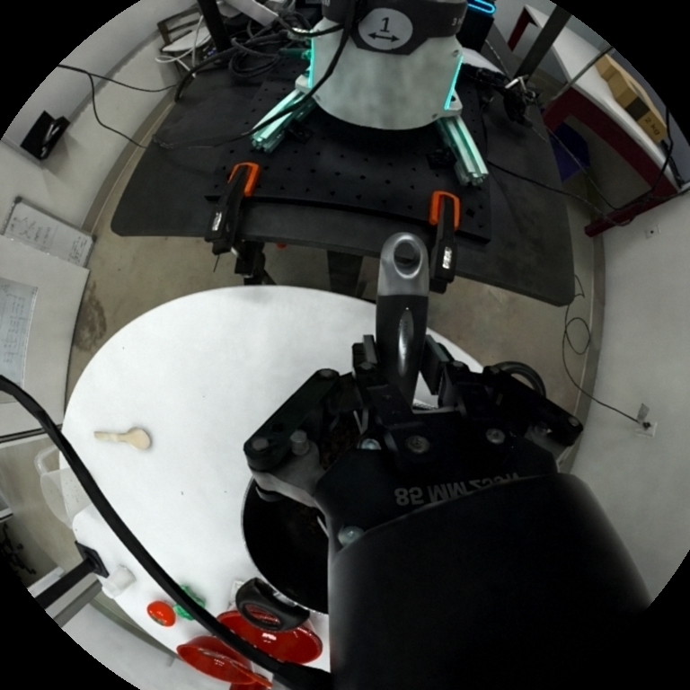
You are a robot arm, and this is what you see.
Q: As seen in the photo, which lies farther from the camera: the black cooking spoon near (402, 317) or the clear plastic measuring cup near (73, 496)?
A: The clear plastic measuring cup.
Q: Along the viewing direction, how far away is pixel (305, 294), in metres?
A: Around 0.306m.
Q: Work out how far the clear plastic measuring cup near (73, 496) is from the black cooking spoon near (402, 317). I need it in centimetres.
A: Around 49.8cm.
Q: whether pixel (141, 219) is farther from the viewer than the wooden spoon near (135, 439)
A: No.
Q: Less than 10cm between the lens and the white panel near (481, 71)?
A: No.
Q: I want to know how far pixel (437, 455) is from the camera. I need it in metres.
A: Around 0.068m.
